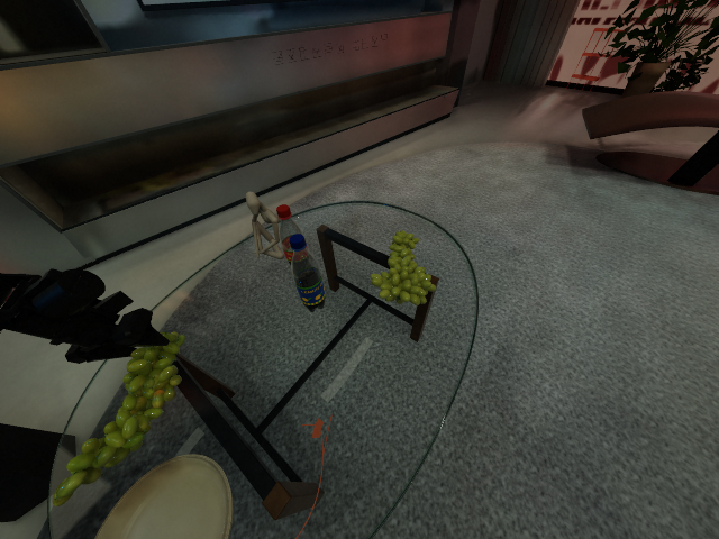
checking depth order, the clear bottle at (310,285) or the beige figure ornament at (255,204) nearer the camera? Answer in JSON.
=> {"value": "clear bottle"}
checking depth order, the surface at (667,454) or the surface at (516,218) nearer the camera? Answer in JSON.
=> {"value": "surface at (667,454)"}
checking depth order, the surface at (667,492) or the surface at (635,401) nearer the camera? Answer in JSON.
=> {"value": "surface at (667,492)"}
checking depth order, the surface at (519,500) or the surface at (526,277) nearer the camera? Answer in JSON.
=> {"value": "surface at (519,500)"}
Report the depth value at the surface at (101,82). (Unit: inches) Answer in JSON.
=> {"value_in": 40.8}
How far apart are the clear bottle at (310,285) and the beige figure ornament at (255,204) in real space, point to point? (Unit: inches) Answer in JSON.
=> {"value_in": 11.0}
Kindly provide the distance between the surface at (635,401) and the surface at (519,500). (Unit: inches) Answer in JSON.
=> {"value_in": 20.6}
